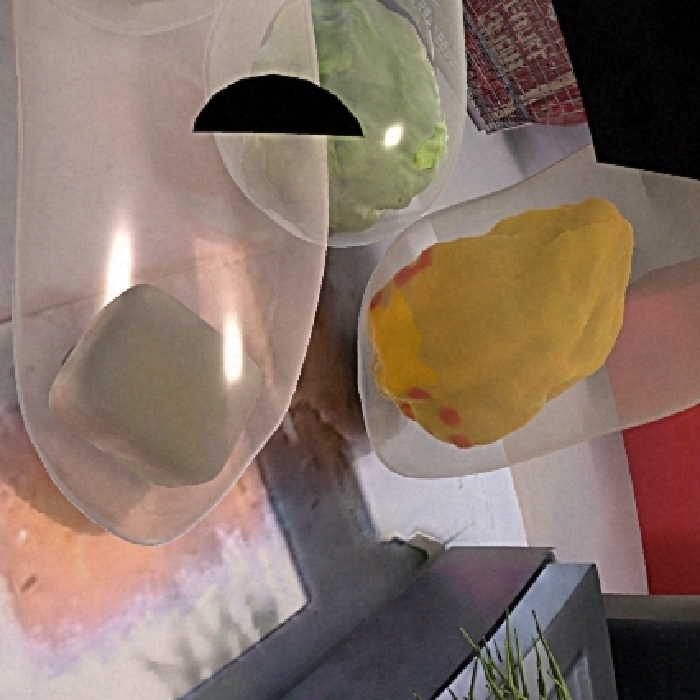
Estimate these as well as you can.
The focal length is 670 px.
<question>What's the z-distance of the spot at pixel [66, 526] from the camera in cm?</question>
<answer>34.6 cm.</answer>
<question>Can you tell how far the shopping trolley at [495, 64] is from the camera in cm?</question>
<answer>171.2 cm.</answer>
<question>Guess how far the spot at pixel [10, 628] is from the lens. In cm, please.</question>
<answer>30.8 cm.</answer>
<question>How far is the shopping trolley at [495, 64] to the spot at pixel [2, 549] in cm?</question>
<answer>175.8 cm.</answer>
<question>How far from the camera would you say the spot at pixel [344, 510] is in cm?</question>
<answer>50.7 cm.</answer>
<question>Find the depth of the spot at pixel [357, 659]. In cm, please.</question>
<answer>44.3 cm.</answer>
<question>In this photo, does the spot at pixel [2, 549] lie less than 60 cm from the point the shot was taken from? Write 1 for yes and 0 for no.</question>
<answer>1</answer>
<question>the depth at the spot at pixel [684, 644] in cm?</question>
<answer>47.8 cm.</answer>
